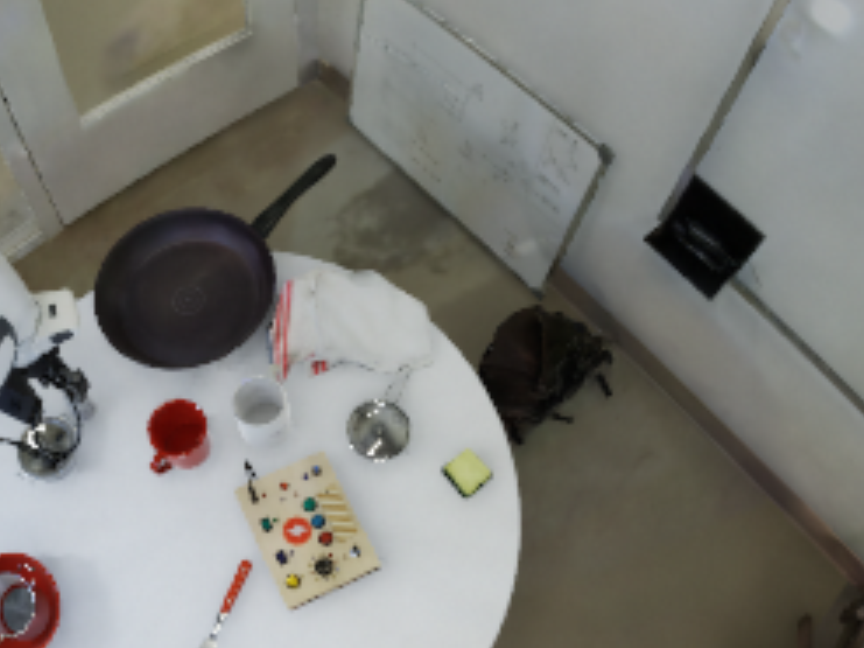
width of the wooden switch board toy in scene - 0.15 m
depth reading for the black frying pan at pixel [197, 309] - 1.21 m
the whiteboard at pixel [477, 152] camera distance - 2.03 m
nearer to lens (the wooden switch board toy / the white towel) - the wooden switch board toy
